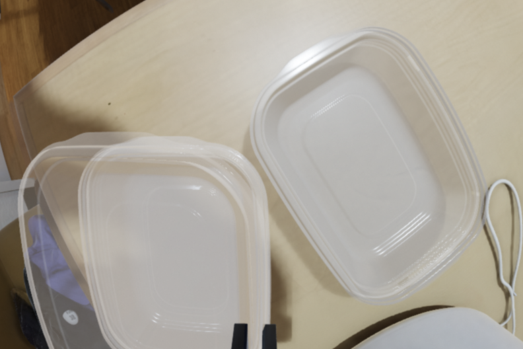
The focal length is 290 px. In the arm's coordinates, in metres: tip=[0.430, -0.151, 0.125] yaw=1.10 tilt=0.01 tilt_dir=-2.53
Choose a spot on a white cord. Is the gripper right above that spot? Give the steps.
White cord: pixel (489, 224)
Going straight down, the gripper lands at: (257, 276)
Error right in the picture ≈ 0.256 m
Error up in the picture ≈ 0.007 m
Picture right, in the arm's axes = (cos(yaw), sin(yaw)) = (cos(1.10), sin(1.10)) = (0.454, 0.891)
Picture up, in the arm's axes = (-sin(yaw), cos(yaw)) = (-0.891, 0.454)
Move = error right · picture right + error up · picture up = 0.256 · (0.454, 0.891) + 0.007 · (-0.891, 0.454) = (0.110, 0.231) m
Target = tip + move = (0.430, -0.151) + (0.110, 0.231) = (0.540, 0.080) m
Distance to move = √(0.110² + 0.231²) = 0.256 m
Lined up (within 0.02 m)? 0.256 ≥ 0.02, so no
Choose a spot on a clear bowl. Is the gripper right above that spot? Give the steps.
Clear bowl: pixel (351, 125)
Going straight down, the gripper lands at: (257, 276)
Error right in the picture ≈ 0.081 m
Error up in the picture ≈ 0.115 m
Picture right, in the arm's axes = (cos(yaw), sin(yaw)) = (cos(1.10), sin(1.10)) = (0.454, 0.891)
Picture up, in the arm's axes = (-sin(yaw), cos(yaw)) = (-0.891, 0.454)
Move = error right · picture right + error up · picture up = 0.081 · (0.454, 0.891) + 0.115 · (-0.891, 0.454) = (-0.066, 0.124) m
Target = tip + move = (0.430, -0.151) + (-0.066, 0.124) = (0.364, -0.027) m
Distance to move = √((-0.066)² + 0.124²) = 0.140 m
Lined up (within 0.02 m)? 0.140 ≥ 0.02, so no
